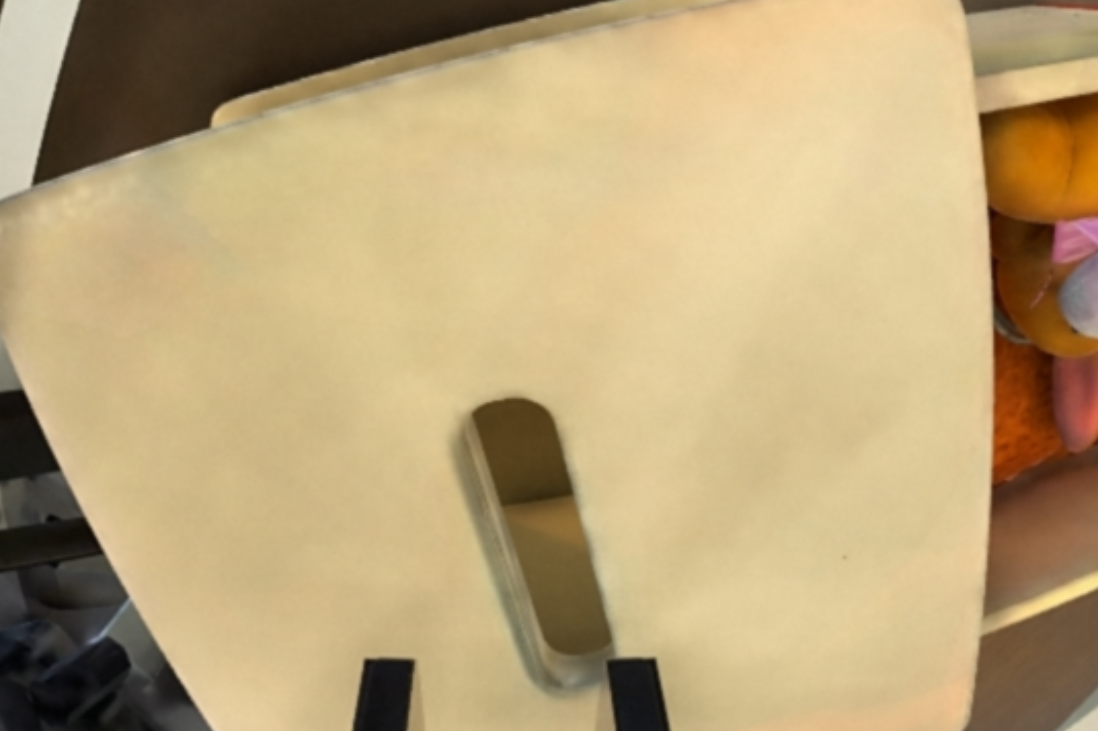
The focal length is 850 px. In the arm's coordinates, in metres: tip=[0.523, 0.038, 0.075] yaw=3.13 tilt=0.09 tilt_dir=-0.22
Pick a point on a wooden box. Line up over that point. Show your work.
Wooden box: at (739, 218)
Going straight down, the gripper lands at: (518, 633)
Error right in the picture ≈ 0.028 m
Error up in the picture ≈ 0.071 m
Picture right, in the arm's axes = (cos(yaw), sin(yaw)) = (cos(3.13), sin(3.13)) = (-1.000, 0.012)
Picture up, in the arm's axes = (-sin(yaw), cos(yaw)) = (-0.012, -1.000)
Move = error right × picture right + error up × picture up = 0.028 × (-1.000, 0.012) + 0.071 × (-0.012, -1.000) = (-0.029, -0.071) m
Goal = tip + move = (0.523, 0.038) + (-0.029, -0.071) = (0.494, -0.033) m
Distance to move = √((-0.029)² + (-0.071)²) = 0.077 m
Lined up already (within 0.02 m)? 0.077 ≥ 0.02, so no
